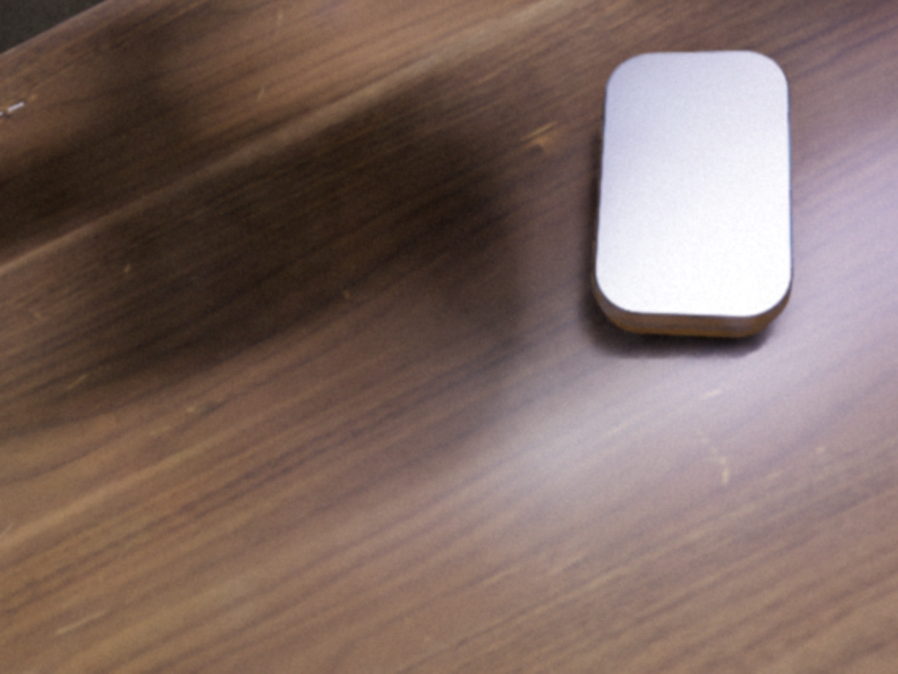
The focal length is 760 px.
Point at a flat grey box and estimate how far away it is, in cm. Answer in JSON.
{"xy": [702, 201], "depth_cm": 24.2}
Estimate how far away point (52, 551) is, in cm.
26.9
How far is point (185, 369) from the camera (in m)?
0.282
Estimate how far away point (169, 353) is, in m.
0.286
